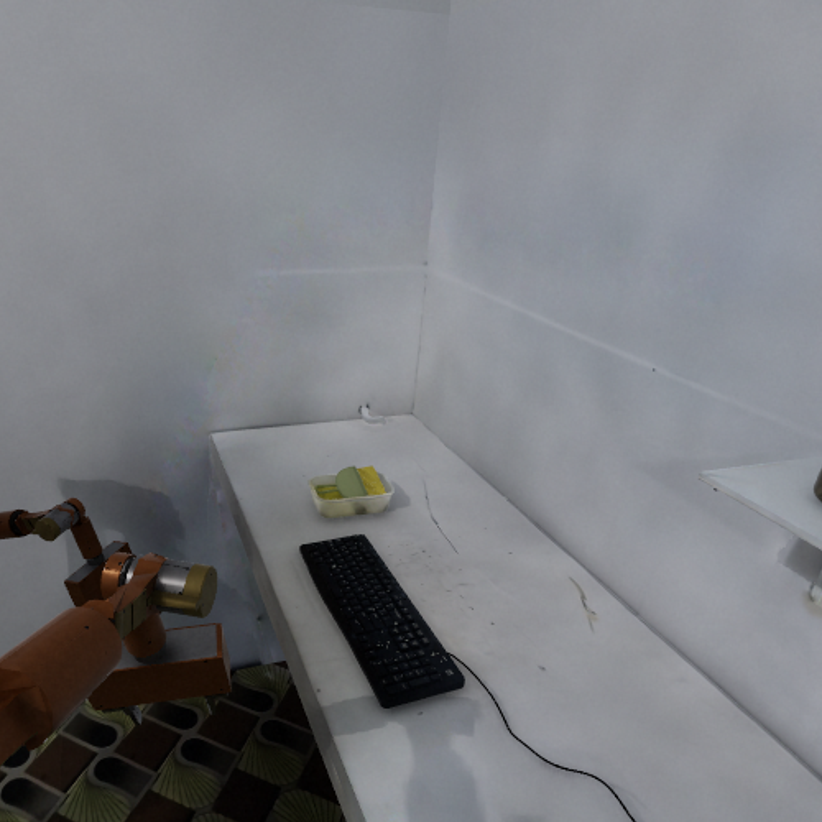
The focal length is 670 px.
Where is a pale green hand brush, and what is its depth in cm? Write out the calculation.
Position in the image: (352, 479)
Edge pixels: (315, 485), (379, 478)
Size in pixels = sqrt((379 - 315)^2 + (485 - 478)^2) = 64 px
Physical size ≈ 15.2 cm
Depth = focal length * physical size / size in pixels = 670 * 15.2 / 64 = 159.1 cm
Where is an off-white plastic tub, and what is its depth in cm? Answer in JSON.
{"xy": [349, 503], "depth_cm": 145.7}
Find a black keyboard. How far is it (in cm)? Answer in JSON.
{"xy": [357, 569], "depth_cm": 126.9}
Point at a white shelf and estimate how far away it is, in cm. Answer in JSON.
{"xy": [816, 525], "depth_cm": 64.0}
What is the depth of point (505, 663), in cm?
108.8
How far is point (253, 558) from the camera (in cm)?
140.8
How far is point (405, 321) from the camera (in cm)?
189.7
